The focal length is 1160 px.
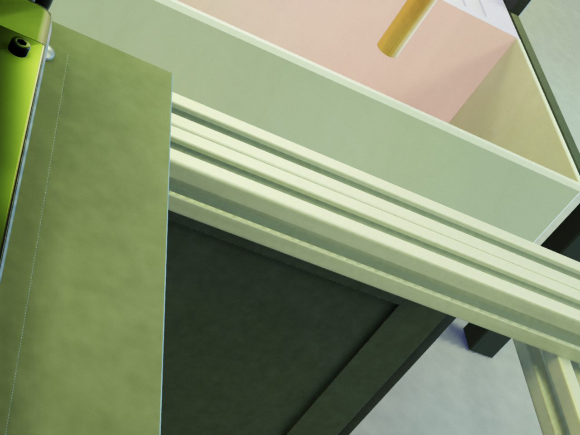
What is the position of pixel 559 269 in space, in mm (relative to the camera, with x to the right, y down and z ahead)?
(110, 21, 476)

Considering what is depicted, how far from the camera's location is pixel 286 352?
2.621 ft

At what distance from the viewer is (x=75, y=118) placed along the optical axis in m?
0.35

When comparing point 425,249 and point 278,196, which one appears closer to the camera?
point 278,196

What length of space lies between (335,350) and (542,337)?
360mm

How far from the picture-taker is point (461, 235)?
444 millimetres

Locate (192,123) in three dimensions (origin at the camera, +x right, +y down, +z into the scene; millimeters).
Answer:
(-33, -32, 400)

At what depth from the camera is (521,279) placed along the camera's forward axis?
44.7 cm

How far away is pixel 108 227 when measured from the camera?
0.32 m

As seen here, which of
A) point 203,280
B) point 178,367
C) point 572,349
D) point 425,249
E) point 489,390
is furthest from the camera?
point 489,390

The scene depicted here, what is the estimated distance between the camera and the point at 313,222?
0.40 metres

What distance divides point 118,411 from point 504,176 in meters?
0.45

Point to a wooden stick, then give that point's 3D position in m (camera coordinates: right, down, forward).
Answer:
(397, 40), at (0.066, -0.109, 0.714)

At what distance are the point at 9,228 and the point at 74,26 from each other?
391 millimetres

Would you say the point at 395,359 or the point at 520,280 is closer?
the point at 520,280

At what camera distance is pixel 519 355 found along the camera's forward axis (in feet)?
1.58

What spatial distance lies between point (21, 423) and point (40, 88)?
0.407 feet

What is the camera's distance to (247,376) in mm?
812
